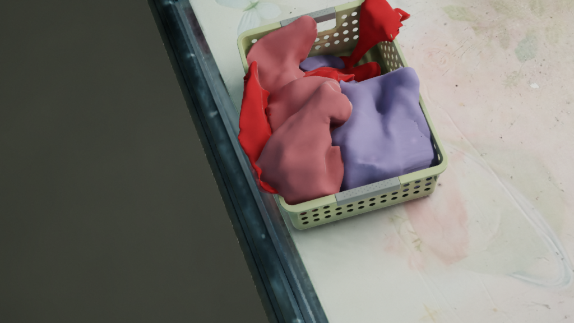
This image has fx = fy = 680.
The green plastic basket at (379,190) is how far from the camera?
A. 46.7 centimeters
B. 80.7 centimeters
=> B
Which has more distance from the camera: the spot at pixel (390,66) or the spot at pixel (514,290)?
A. the spot at pixel (514,290)
B. the spot at pixel (390,66)
=> B
In this picture, how far from the camera is the spot at pixel (379,219)?
A. 87.9 centimeters
B. 56.1 centimeters
C. 137.7 centimeters
=> A
